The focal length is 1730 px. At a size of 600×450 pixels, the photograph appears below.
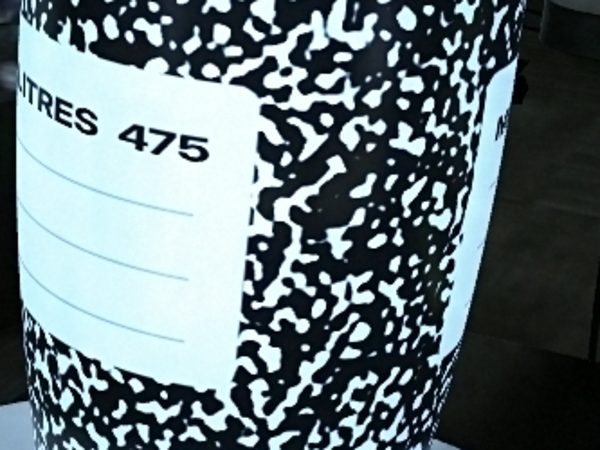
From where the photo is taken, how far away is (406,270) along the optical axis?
283 mm

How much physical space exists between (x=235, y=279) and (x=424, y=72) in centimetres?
4.4

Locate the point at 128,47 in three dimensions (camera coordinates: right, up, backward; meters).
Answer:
(-0.026, 0.027, -0.266)

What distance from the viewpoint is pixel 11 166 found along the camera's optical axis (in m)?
2.062

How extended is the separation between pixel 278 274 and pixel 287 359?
16mm

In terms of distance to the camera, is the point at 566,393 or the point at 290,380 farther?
the point at 566,393

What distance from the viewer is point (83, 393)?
0.965 feet

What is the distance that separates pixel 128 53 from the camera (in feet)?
0.875

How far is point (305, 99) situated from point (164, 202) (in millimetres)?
28

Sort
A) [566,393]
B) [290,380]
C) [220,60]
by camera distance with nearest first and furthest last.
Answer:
[220,60], [290,380], [566,393]

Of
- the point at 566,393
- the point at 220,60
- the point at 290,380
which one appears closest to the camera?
the point at 220,60

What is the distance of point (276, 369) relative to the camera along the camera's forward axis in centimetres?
28.2

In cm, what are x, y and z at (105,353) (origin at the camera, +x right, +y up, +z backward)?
(-3.2, -2.2, -28.8)

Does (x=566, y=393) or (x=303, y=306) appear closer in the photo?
(x=303, y=306)

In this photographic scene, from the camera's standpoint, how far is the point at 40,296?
0.975ft

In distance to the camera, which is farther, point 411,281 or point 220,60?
point 411,281

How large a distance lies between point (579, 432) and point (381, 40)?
223 millimetres

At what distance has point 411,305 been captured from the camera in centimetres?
28.8

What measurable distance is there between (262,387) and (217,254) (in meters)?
0.025

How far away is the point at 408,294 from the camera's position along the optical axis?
0.938 ft

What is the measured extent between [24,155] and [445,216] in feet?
0.238

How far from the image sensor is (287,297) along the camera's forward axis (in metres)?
0.276

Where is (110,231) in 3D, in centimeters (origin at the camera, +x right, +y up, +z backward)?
(-3.1, -0.1, -27.8)
